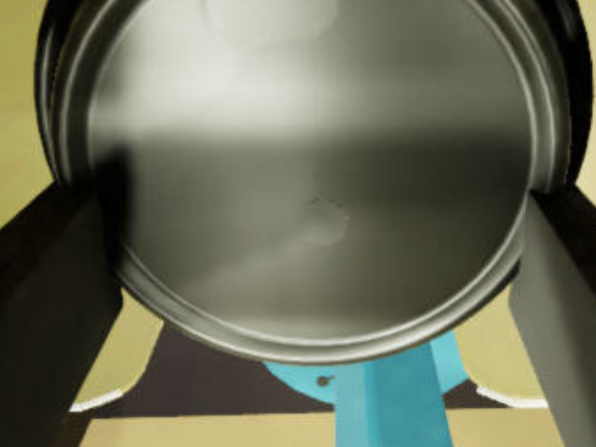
How far would I have to move to get from the black lid at (259, 41) to the spot at pixel (178, 21) in a straight line?
1.1cm.
Give the depth of the black lid at (259, 41) relative to the camera.
a. 4.5cm b. 6.8cm
b. 6.8cm
I'd like the distance from the camera to the spot at pixel (178, 21).
a. 3.2cm b. 7.0cm
b. 7.0cm
What distance is there between the spot at pixel (118, 210) and the spot at pixel (268, 65)?
a. 3.2cm b. 0.9cm c. 1.4cm d. 2.1cm
a. 3.2cm
Estimate the distance between the camera and the spot at pixel (268, 65).
a. 4.3cm b. 7.2cm c. 12.1cm
b. 7.2cm
Now find how far the spot at pixel (486, 275) is from the spot at pixel (545, 359).
a. 7.4cm b. 2.7cm c. 1.6cm d. 4.5cm
c. 1.6cm
